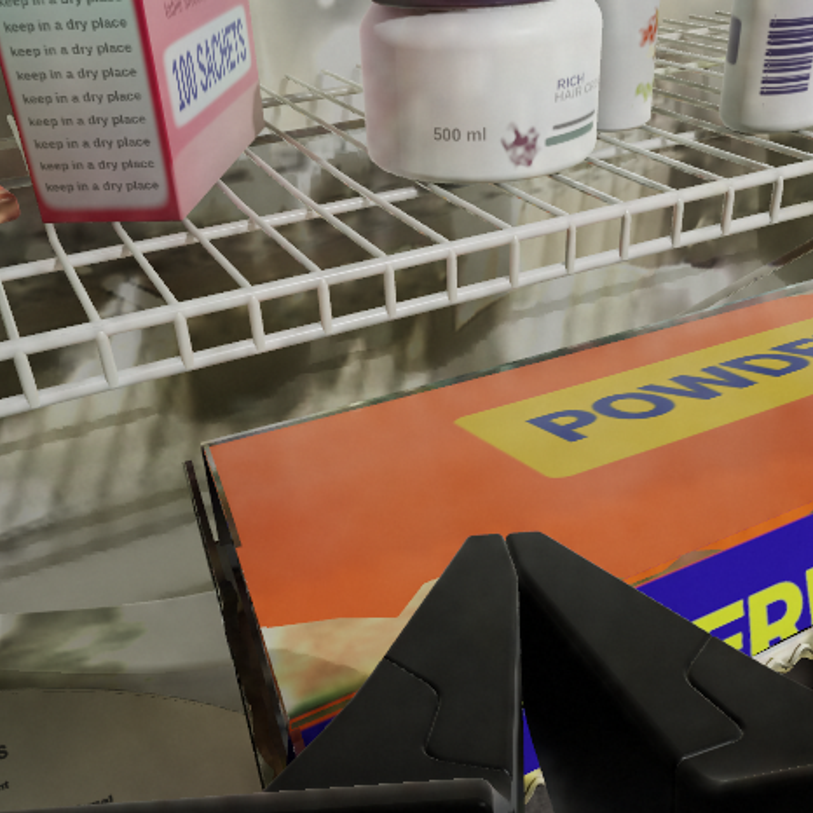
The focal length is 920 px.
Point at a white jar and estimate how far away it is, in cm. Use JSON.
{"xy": [449, 84], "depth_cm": 36.9}
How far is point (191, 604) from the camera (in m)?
0.447
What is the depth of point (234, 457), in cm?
26.2
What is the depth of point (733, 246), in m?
0.871
